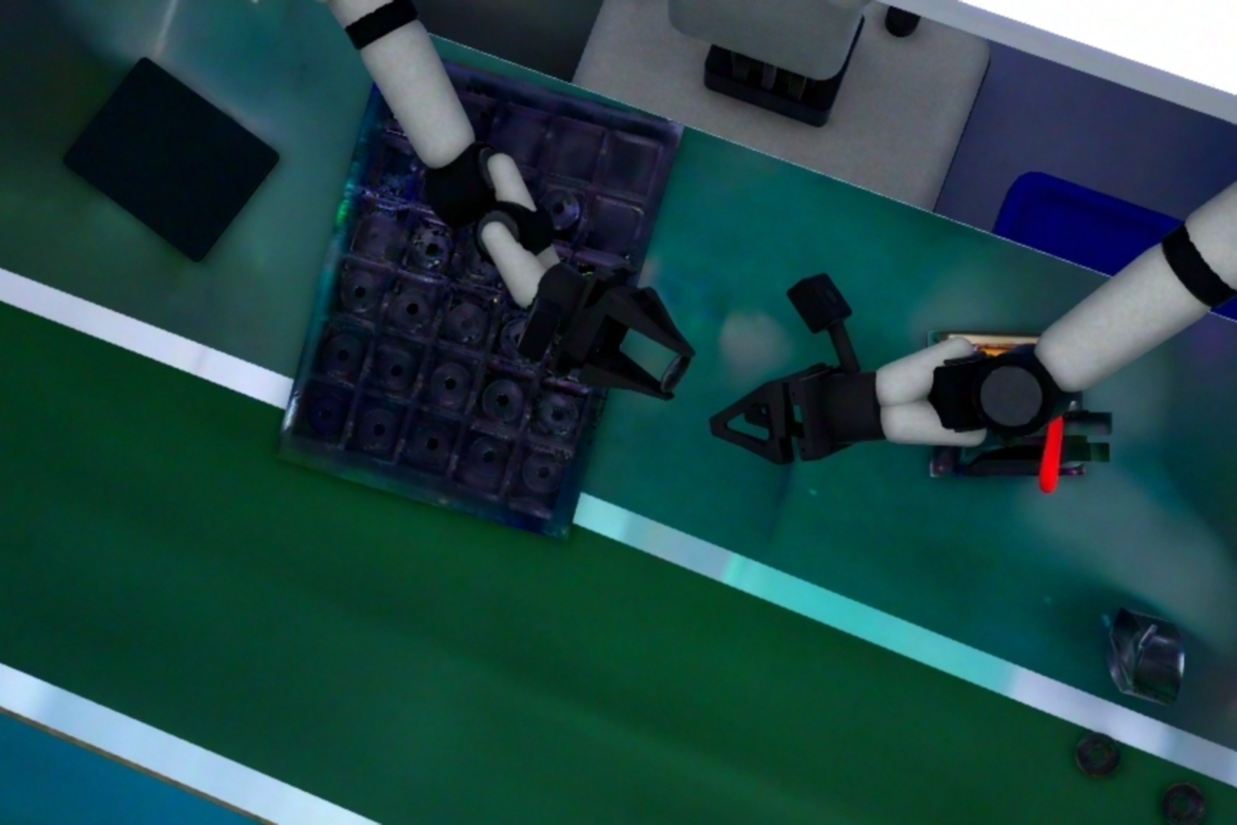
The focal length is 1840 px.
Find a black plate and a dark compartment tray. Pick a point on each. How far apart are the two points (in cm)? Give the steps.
Black plate: at (139, 141), depth ≈ 183.8 cm
Dark compartment tray: at (381, 235), depth ≈ 181.0 cm
Difference across the image ≈ 26.3 cm
Depth difference = 183.8 - 181.0 = 2.8 cm
Distance = √(difference across the image² + depth difference²) = √(26.3² + 2.8²) = 26.4 cm
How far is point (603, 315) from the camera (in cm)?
155.2
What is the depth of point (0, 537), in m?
1.813
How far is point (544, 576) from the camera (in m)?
1.760
